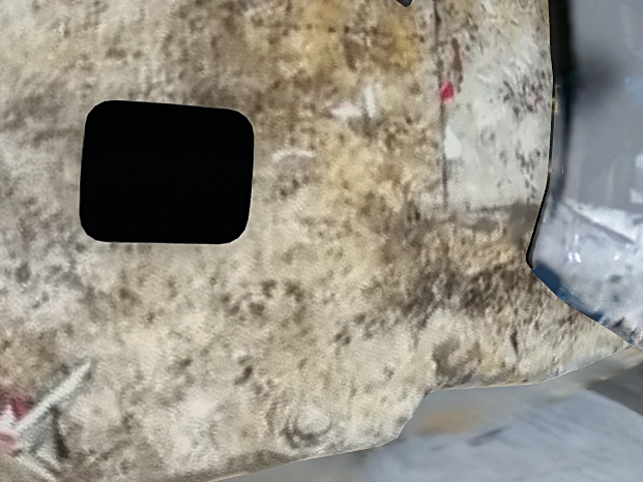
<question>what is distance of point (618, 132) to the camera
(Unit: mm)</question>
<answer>The depth is 210 mm.</answer>
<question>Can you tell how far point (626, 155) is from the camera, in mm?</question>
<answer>Roughly 210 mm from the viewpoint.</answer>
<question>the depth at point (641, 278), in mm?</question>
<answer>Around 212 mm.</answer>
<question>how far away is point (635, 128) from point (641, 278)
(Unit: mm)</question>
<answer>Straight line: 73 mm.</answer>
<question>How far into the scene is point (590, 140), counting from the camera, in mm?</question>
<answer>That's 216 mm.</answer>
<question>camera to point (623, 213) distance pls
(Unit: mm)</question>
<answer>Point (623, 213) sits about 212 mm away.</answer>
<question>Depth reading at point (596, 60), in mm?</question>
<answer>I'd estimate 209 mm.</answer>
